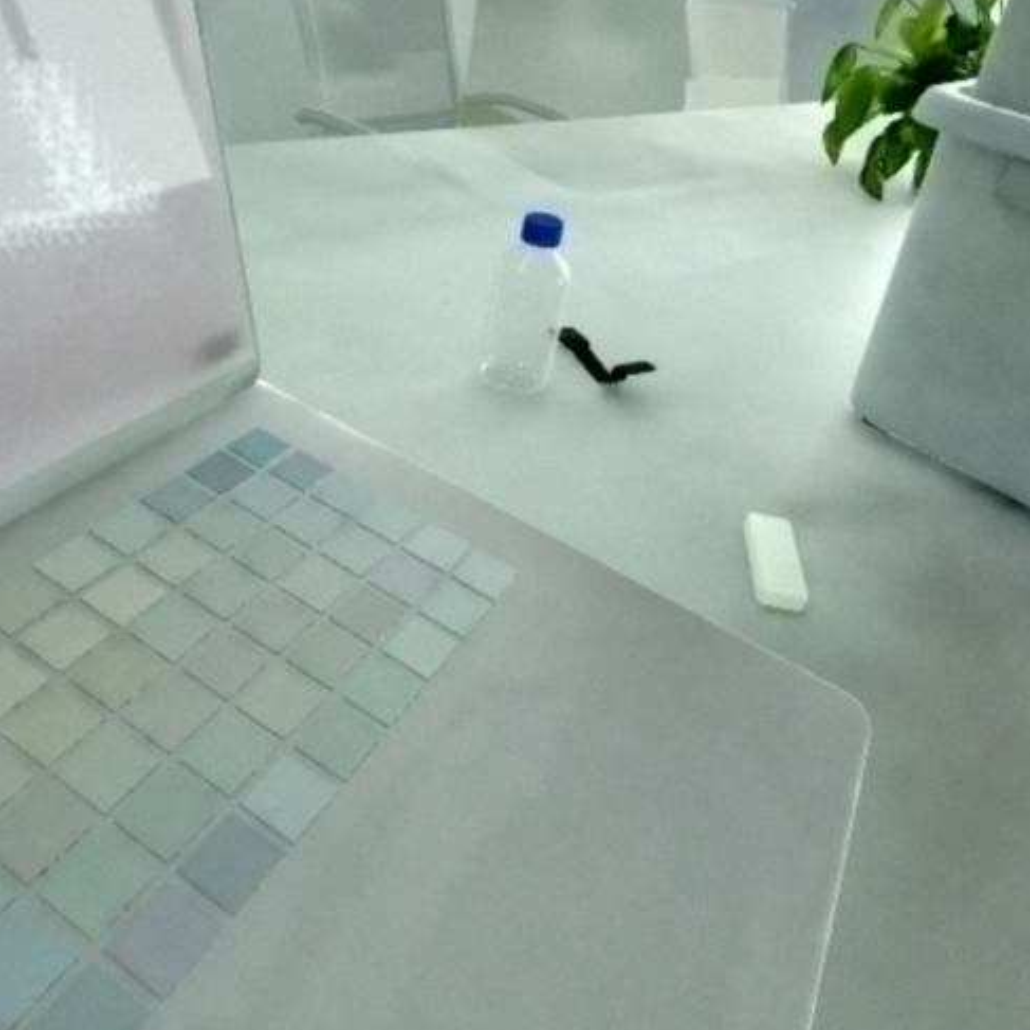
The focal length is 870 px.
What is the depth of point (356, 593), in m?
0.249
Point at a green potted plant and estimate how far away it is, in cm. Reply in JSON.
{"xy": [954, 43], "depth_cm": 128.4}
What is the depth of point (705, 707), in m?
0.242
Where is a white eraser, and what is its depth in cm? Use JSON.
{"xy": [787, 582], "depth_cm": 54.8}
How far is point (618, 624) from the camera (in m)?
0.261
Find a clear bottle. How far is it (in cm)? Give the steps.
Pixel: (534, 276)
Endpoints: (512, 392), (538, 247)
Apparent size = sqrt((538 - 512)^2 + (392 - 247)^2) = 147 px
True size ≈ 11.9 cm
Depth = focal length * true size / apparent size = 870 * 11.9 / 147 = 70.4 cm
